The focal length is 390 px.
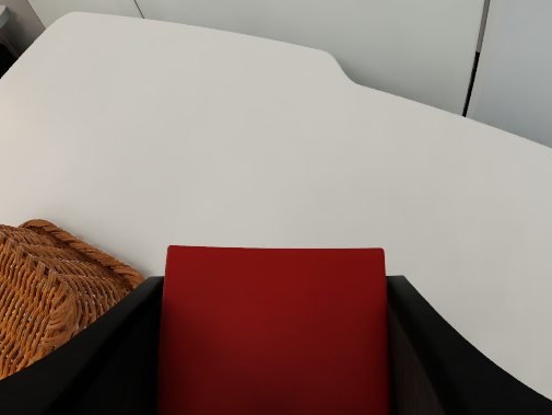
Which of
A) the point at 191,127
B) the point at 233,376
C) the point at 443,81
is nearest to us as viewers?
the point at 233,376

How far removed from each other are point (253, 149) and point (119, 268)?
127 mm

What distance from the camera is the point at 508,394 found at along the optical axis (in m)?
0.044

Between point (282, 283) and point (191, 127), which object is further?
point (191, 127)

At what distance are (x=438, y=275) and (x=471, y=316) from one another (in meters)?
0.032

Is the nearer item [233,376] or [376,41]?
[233,376]

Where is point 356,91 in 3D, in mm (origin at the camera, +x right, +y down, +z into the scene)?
(62, -89, 284)

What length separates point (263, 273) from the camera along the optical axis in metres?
0.080

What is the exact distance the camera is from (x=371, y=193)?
244mm

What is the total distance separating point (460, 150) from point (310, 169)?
10.4 cm

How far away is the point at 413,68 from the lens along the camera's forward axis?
0.925ft

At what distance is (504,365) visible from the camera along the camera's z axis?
0.177m

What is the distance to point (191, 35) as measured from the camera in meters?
0.369

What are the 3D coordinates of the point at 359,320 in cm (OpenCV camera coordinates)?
(1.6, 2.3, 7.5)

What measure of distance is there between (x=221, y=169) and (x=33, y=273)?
14.9cm

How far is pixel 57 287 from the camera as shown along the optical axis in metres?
0.188

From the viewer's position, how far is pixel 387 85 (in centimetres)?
31.6
